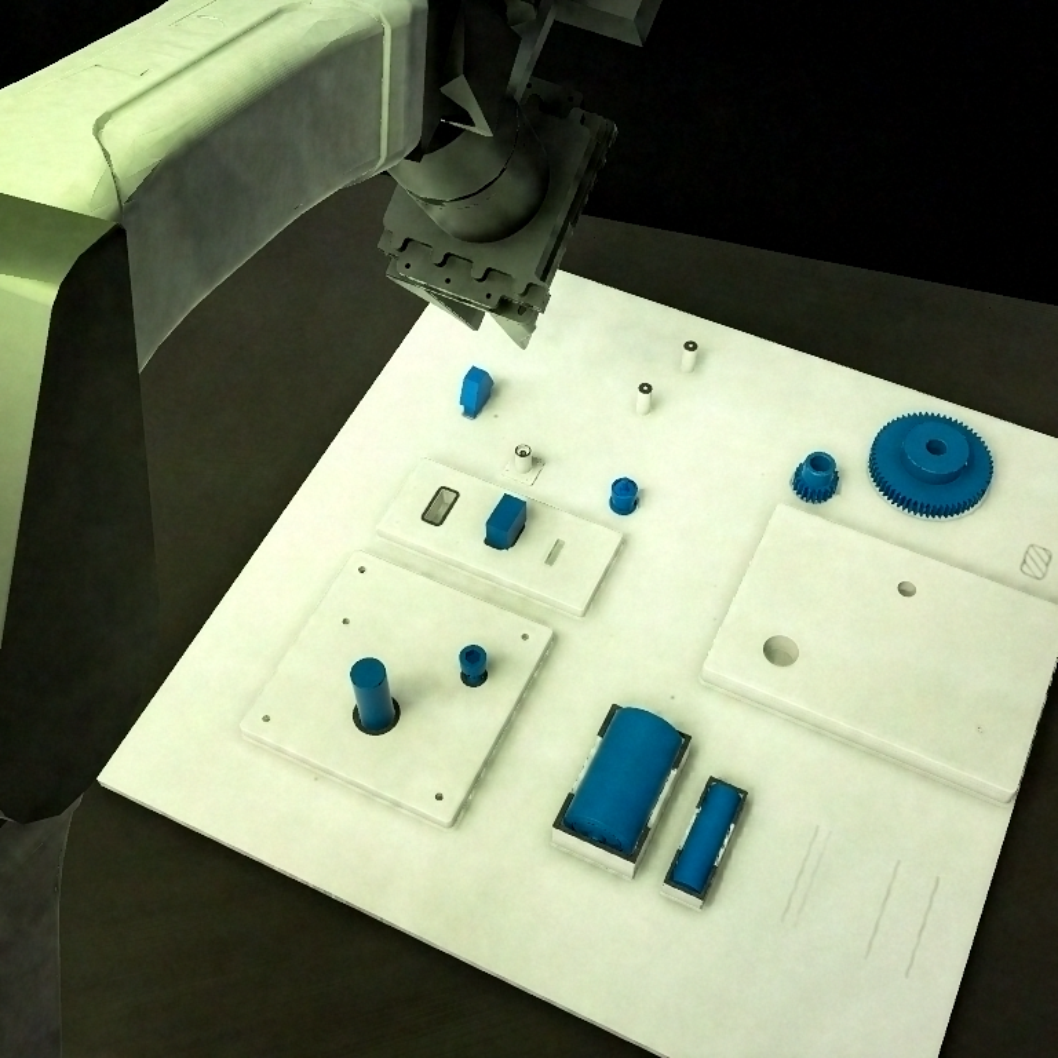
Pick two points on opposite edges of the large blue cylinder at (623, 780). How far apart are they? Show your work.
True size ~ 6.1 cm
Edge pixels: (596, 840), (654, 713)
Apparent size = sqrt((654 - 596)**2 + (840 - 713)**2) = 140 px
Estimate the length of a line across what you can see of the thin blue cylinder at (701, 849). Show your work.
True size ~ 5.0 cm
Edge pixels: (685, 887), (729, 786)
Apparent size = sqrt((729 - 685)**2 + (887 - 786)**2) = 110 px
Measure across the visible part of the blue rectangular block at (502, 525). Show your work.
True size ~ 2.6 cm
Edge pixels: (492, 543), (519, 498)
Apparent size = sqrt((519 - 492)**2 + (543 - 498)**2) = 52 px
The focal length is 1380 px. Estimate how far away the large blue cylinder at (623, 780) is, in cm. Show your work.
Distance from the camera = focal length * true size / apparent size = 1380 * 6.1 / 140 = 60.1 cm
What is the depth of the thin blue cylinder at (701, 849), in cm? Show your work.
Distance from the camera = focal length * true size / apparent size = 1380 * 5.0 / 110 = 62.7 cm
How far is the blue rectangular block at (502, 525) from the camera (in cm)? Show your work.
Distance from the camera = focal length * true size / apparent size = 1380 * 2.6 / 52 = 69.0 cm
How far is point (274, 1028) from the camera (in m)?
0.581
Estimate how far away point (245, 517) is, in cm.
72.7
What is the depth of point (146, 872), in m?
0.620
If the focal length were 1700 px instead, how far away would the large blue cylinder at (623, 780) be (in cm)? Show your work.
Distance from the camera = focal length * true size / apparent size = 1700 * 6.1 / 140 = 74.1 cm
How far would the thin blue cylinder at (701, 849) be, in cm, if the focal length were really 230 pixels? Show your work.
Distance from the camera = focal length * true size / apparent size = 230 * 5.0 / 110 = 10.5 cm
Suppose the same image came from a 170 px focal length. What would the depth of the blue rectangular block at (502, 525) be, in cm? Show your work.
Distance from the camera = focal length * true size / apparent size = 170 * 2.6 / 52 = 8.5 cm
